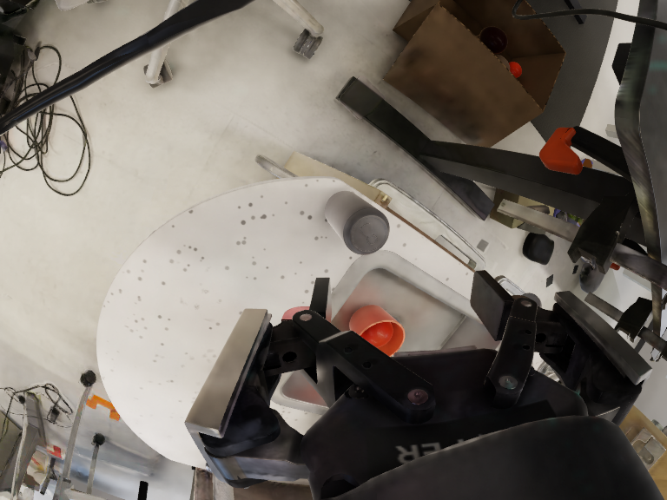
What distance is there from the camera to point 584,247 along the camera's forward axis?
20.9 cm

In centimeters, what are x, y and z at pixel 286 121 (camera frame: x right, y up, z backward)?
(-11.5, 31.1, -68.9)

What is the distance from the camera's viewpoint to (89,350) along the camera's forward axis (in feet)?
2.53

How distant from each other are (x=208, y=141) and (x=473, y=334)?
26.77 inches

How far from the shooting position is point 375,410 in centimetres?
7.0

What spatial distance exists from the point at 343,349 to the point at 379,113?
0.72m

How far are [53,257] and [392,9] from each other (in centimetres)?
119.3

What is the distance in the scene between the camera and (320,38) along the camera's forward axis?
1.890 ft

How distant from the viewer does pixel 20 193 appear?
538 millimetres

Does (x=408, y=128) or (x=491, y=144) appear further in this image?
(x=491, y=144)

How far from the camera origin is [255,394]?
78 mm

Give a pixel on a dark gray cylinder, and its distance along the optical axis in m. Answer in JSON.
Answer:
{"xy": [358, 220], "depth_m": 0.160}

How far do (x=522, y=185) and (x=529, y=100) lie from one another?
1.061 feet

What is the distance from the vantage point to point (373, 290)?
32.8 cm

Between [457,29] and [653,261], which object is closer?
[653,261]

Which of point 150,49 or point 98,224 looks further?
point 98,224

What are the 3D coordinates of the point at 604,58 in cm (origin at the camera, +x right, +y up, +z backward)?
(126.0, 89.2, -81.0)

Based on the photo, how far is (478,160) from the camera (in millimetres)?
543
